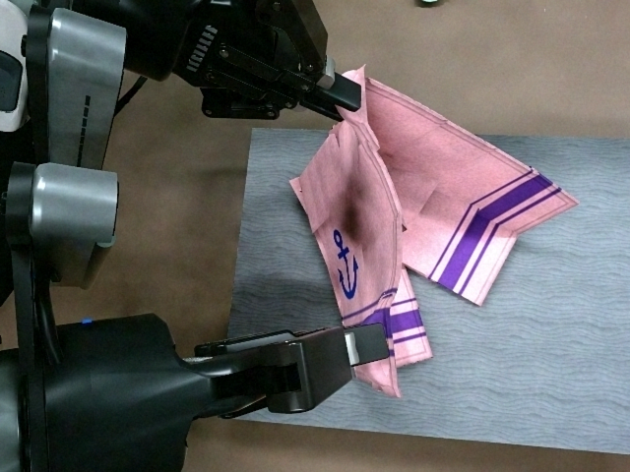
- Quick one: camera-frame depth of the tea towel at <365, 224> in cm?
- roughly 35.7 centimetres
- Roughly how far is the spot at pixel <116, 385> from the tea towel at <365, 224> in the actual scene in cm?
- roughly 24.6 centimetres
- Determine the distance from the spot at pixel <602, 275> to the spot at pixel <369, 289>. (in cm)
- roughly 30.7 centimetres
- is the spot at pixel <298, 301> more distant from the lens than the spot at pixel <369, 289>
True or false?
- true
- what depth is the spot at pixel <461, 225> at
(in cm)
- roughly 46.8 centimetres
